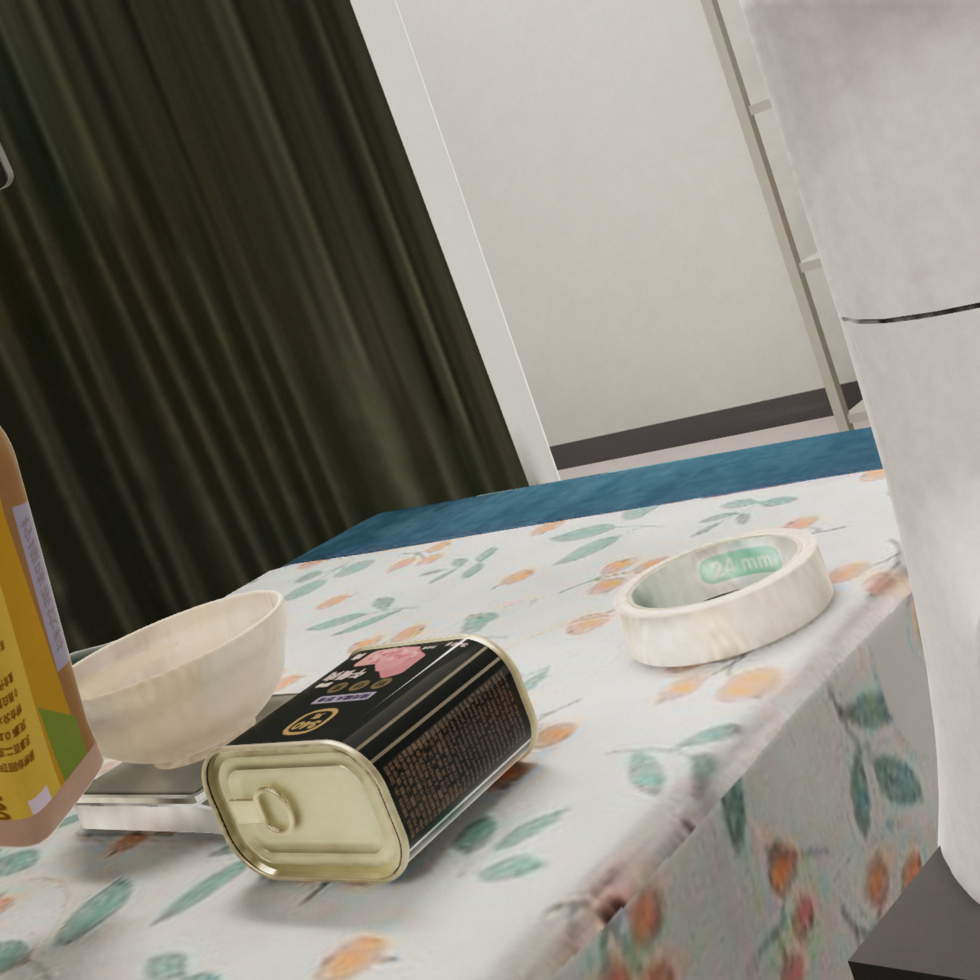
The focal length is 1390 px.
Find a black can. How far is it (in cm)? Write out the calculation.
Location: (425, 749)
Edges: (240, 859), (516, 665)
Size in pixels = sqrt((516 - 240)^2 + (859 - 665)^2) = 337 px
True size: about 12.9 cm
Depth = focal length * true size / size in pixels = 1390 * 12.9 / 337 = 53.2 cm
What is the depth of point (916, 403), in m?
0.29
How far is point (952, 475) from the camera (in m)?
0.28
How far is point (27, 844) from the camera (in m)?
0.51
